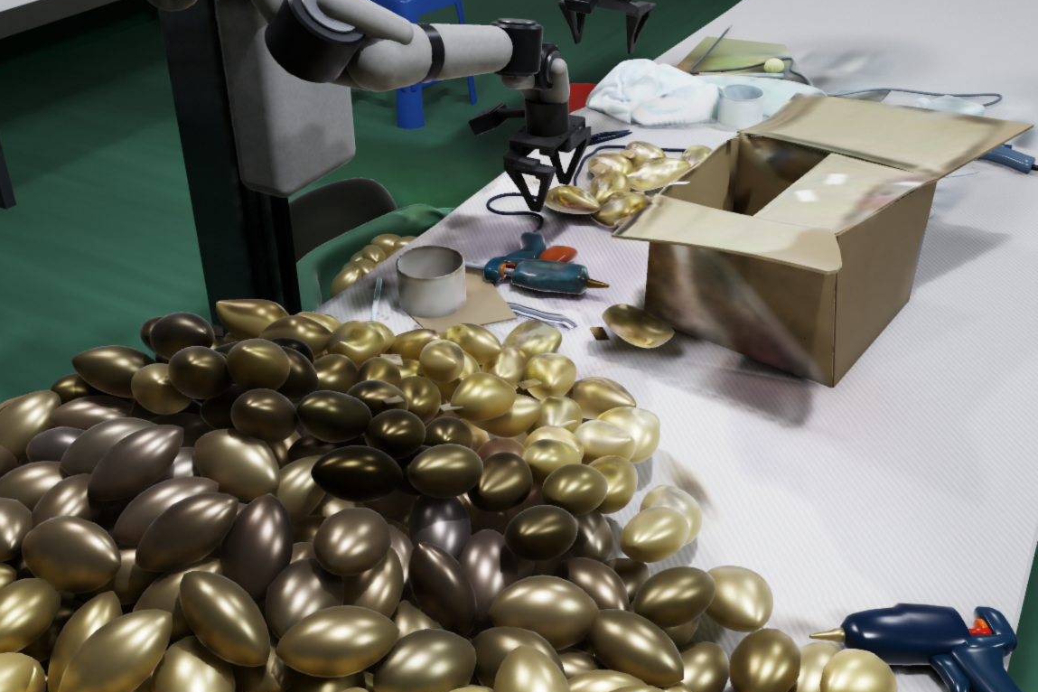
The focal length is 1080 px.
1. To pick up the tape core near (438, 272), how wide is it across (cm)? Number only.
8.6
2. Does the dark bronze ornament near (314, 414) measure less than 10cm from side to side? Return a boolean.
True
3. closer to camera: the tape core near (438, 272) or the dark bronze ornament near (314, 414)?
dark bronze ornament
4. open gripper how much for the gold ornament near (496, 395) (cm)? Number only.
5.5
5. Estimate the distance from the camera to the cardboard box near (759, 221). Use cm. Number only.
118.4
